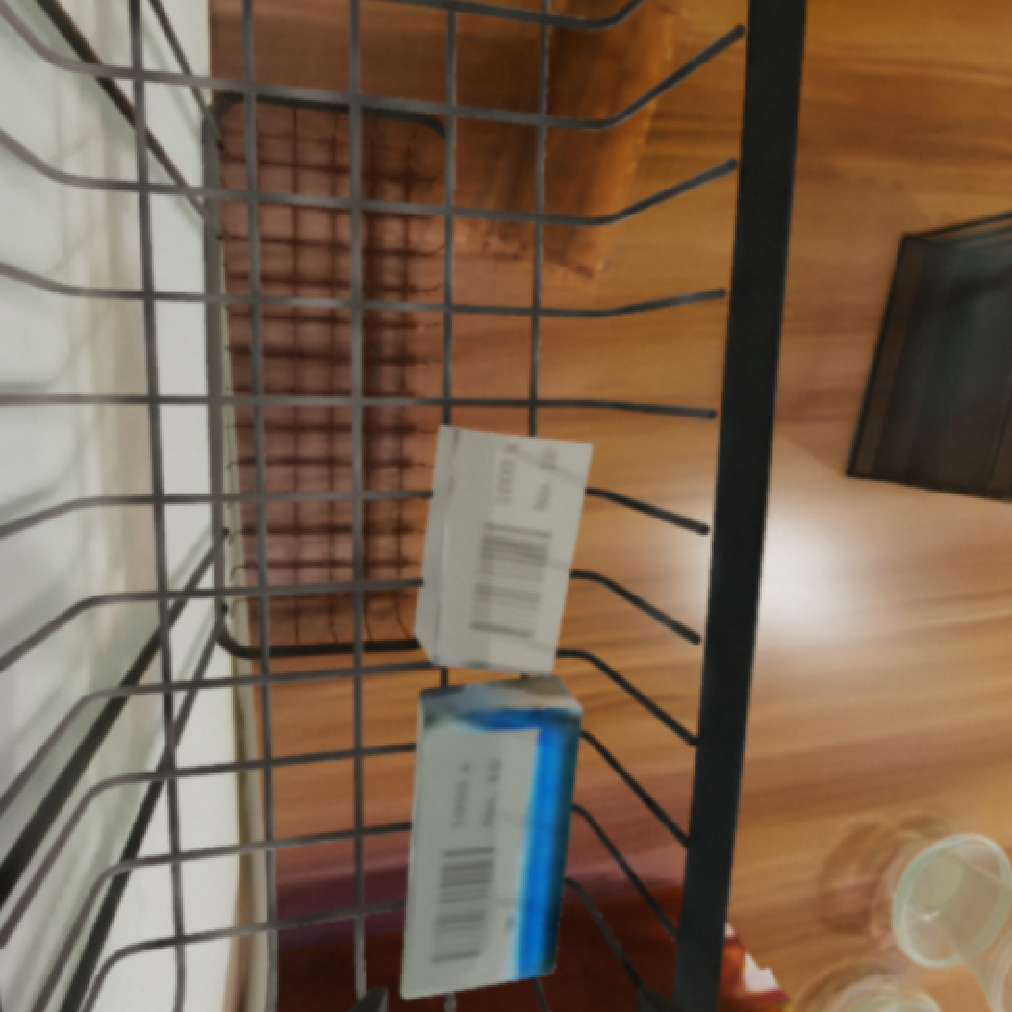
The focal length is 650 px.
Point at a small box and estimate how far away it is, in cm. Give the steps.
Location: (501, 882)
Edge pixels: (483, 984), (502, 679)
Size in the image = √((502 − 483)² + (984 − 679)²) = 306 px
Actual size ≈ 7.1 cm
Distance from the camera = focal length × actual size ÷ size in the image = 650 × 7.1 ÷ 306 = 15.1 cm
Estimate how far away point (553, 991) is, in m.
0.412
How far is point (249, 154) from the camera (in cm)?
13.3
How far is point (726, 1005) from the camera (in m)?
0.408
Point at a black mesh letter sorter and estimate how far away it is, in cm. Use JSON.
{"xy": [984, 335], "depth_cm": 39.5}
